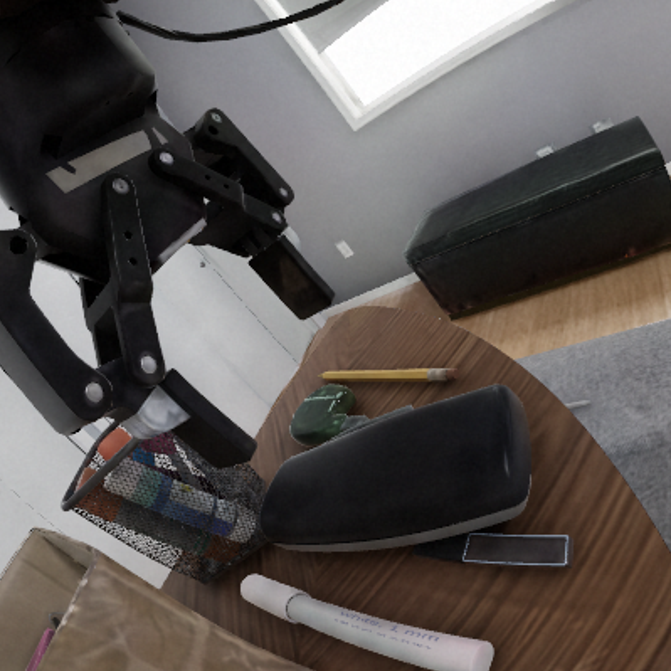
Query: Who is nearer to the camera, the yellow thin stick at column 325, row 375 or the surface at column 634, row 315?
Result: The yellow thin stick at column 325, row 375 is the nearer one.
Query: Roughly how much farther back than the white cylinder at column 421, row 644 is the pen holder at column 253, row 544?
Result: 0.130 m more distance.
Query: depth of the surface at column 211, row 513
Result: 0.249 m from the camera.
